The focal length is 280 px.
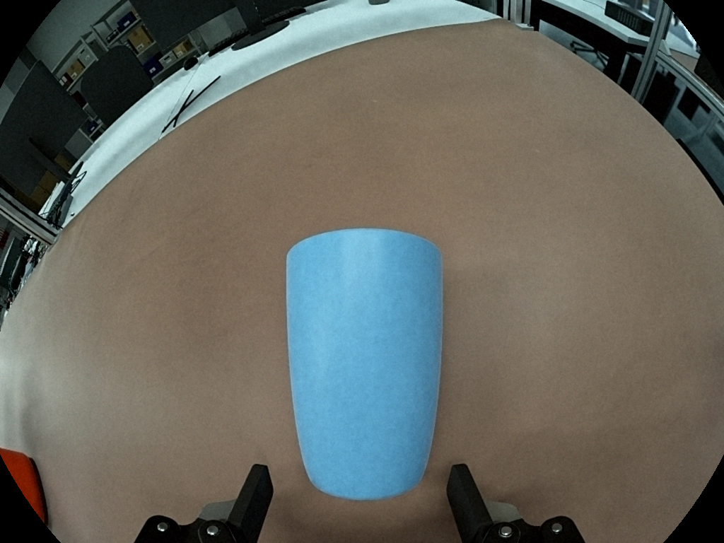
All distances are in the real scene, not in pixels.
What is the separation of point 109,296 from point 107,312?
2.2 cm

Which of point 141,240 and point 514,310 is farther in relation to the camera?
point 141,240

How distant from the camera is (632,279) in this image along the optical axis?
13.7cm

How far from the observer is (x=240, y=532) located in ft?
0.203

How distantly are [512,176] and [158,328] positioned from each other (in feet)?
1.111

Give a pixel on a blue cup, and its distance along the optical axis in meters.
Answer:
(341, 382), 0.094 meters

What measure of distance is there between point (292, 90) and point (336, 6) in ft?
2.155

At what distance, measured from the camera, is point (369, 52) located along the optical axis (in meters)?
0.342

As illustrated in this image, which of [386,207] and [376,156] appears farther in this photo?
[376,156]

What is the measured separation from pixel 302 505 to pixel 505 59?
0.527 metres

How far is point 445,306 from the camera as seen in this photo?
0.166m

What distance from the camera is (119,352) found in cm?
21.3

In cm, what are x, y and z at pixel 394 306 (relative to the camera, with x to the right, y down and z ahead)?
(1.2, 1.3, 10.0)

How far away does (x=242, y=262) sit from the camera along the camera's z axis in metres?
0.216

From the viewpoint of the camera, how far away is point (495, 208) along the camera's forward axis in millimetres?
186

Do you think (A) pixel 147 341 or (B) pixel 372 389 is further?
(A) pixel 147 341

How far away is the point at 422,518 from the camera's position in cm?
11.4

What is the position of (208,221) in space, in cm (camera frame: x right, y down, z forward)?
(-15.4, -5.0, 25.0)
